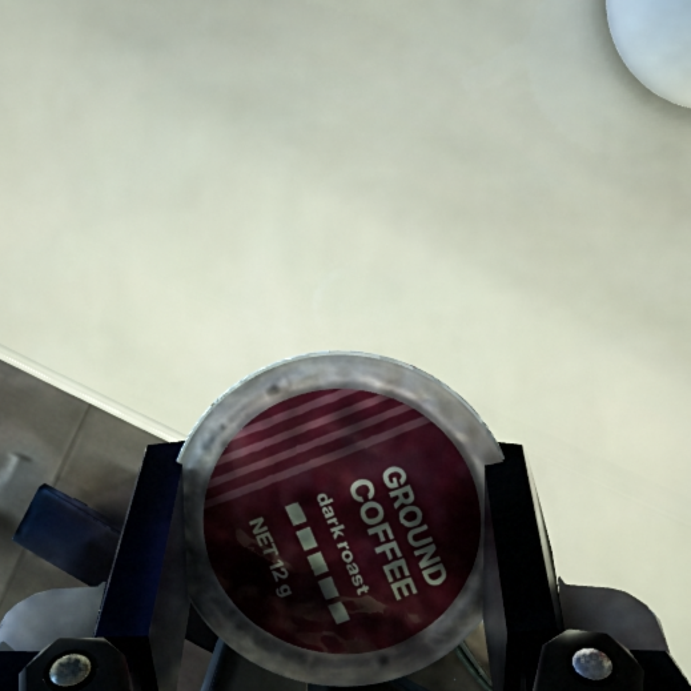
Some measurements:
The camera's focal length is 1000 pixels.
The distance between the lens and the coffee pod @ column 358, row 587 is 14.5 centimetres.
The distance between the lens and the surface at column 590, row 73 is 34.4 centimetres.
The distance between the lens and the surface at column 219, row 171 is 34.9 centimetres.
The distance between the lens and the surface at column 337, row 587 is 14.5 centimetres.
The distance between the lens and the surface at column 637, row 449 is 35.9 centimetres.
The distance between the lens and the surface at column 228, row 354 is 35.7 centimetres.
Relative to the camera, the surface at column 159, row 300 sits at a depth of 35.5 centimetres.
The camera is separated from the surface at column 53, row 95 by 34.7 centimetres.
